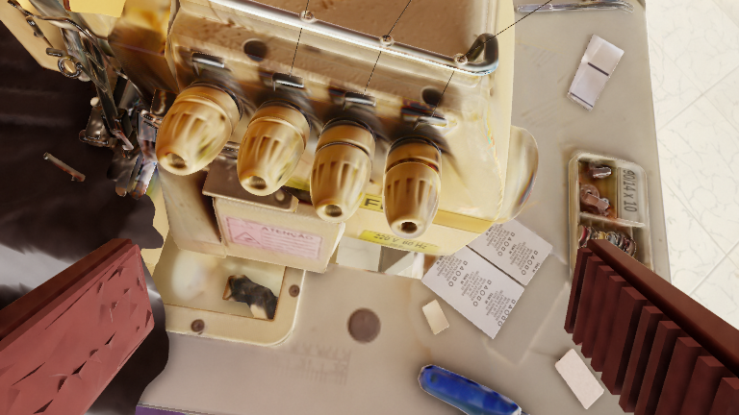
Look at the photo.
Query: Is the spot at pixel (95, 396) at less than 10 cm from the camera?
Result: Yes.
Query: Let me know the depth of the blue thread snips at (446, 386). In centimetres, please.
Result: It's about 31.4 cm away.
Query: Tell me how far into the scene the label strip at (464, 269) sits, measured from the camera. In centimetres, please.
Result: It's 35.8 cm away.
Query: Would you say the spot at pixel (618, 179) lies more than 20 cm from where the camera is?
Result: Yes.
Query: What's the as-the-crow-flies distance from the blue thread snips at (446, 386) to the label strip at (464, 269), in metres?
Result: Somewhere around 0.095 m.
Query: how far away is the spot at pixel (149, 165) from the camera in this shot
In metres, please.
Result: Estimated at 0.238 m.
